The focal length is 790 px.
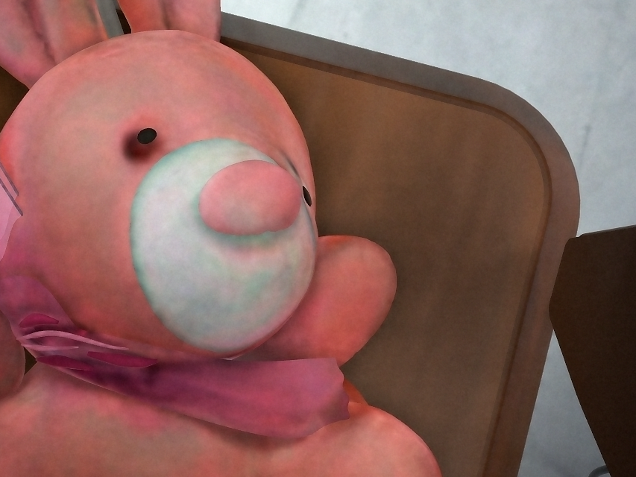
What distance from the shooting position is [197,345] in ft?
0.234

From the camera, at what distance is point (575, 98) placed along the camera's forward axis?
867 mm

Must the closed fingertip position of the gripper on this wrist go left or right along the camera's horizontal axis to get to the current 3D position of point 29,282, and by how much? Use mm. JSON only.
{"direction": "left", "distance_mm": 17}

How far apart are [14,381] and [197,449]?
0.064 ft

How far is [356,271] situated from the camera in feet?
0.253

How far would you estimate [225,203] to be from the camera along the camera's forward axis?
63 millimetres

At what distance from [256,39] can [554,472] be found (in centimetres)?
84.8

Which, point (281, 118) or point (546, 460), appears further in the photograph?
point (546, 460)

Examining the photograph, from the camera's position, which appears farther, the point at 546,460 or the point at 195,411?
the point at 546,460

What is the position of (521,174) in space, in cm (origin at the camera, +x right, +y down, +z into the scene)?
(2.6, -0.8, 10.1)

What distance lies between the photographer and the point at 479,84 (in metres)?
0.108

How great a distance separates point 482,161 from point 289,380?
4.4cm

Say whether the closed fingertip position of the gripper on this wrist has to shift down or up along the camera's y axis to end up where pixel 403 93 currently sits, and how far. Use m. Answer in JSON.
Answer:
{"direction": "up", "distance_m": 0.022}

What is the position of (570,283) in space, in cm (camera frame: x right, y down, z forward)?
(2.8, 0.5, 8.8)

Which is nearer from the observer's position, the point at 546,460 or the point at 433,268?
the point at 433,268

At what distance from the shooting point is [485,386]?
0.100 meters

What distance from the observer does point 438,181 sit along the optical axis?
100mm

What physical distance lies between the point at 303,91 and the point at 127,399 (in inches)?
1.78

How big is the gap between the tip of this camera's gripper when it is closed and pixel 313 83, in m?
0.026

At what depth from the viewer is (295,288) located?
0.070m

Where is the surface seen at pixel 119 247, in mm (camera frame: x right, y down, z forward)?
(-17, 1, 68)

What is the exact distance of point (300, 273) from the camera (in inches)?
2.75

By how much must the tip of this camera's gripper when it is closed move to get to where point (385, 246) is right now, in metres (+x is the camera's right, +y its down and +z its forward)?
(0.018, -0.003, 0.008)

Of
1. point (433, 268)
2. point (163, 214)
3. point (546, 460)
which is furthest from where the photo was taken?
point (546, 460)

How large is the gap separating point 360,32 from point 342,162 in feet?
2.588

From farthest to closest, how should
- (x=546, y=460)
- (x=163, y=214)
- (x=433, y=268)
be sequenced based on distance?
(x=546, y=460), (x=433, y=268), (x=163, y=214)
